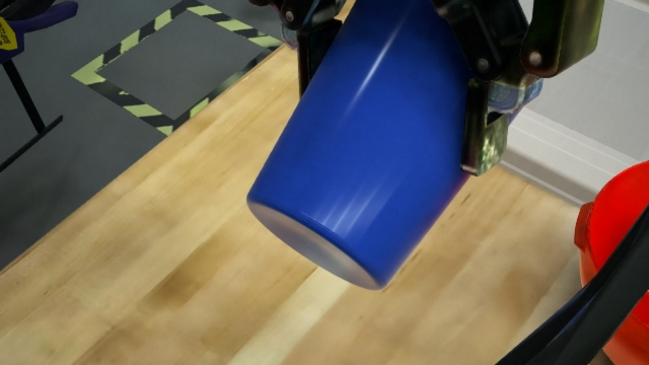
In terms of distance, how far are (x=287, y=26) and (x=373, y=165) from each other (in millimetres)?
79

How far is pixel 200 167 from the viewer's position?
561 millimetres

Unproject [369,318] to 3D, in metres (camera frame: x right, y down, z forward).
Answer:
(0.029, 0.087, 0.467)

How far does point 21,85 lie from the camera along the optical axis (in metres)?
0.94

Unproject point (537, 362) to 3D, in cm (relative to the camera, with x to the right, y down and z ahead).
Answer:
(2.9, 2.4, 9.9)

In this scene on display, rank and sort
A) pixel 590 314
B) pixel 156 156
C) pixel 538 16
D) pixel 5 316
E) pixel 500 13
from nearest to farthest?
1. pixel 590 314
2. pixel 538 16
3. pixel 500 13
4. pixel 5 316
5. pixel 156 156

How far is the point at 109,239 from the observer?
1.710 feet

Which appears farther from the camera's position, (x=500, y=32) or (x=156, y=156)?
(x=156, y=156)

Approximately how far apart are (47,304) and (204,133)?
0.586 feet

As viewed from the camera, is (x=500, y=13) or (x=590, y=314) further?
(x=500, y=13)

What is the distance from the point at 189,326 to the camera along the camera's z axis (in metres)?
0.47

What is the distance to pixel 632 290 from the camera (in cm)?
9.4

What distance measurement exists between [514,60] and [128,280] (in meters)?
0.34

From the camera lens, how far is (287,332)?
1.523ft

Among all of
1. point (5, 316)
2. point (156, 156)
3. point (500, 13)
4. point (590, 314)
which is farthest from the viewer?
point (156, 156)

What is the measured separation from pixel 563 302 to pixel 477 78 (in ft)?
0.86

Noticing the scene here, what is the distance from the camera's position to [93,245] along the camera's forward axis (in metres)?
0.52

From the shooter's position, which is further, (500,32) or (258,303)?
(258,303)

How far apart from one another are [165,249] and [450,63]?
310 millimetres

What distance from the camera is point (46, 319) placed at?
1.579ft

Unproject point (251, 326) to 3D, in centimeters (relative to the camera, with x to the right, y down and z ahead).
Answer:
(-4.6, 9.3, 46.8)

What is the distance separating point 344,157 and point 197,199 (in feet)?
1.00

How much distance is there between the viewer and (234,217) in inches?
20.76
